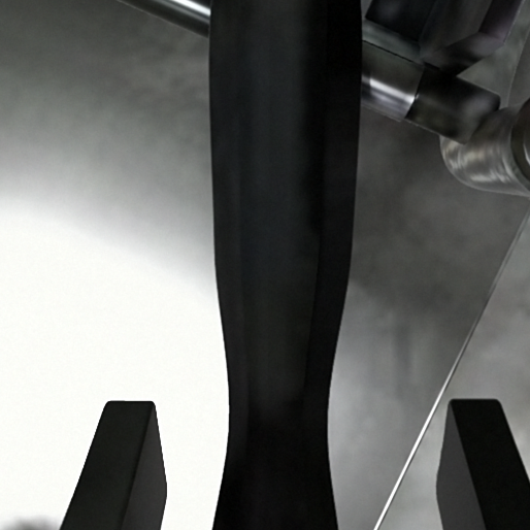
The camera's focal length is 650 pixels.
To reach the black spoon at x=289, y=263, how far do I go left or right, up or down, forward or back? Left by 0 inches / up by 1 inch / forward by 0 inches
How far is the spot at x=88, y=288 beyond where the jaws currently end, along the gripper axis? 3 inches
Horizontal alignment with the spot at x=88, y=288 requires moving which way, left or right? Left
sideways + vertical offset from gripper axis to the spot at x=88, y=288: Left by 2 inches / down by 1 inch
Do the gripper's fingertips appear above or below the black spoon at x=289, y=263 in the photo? Below
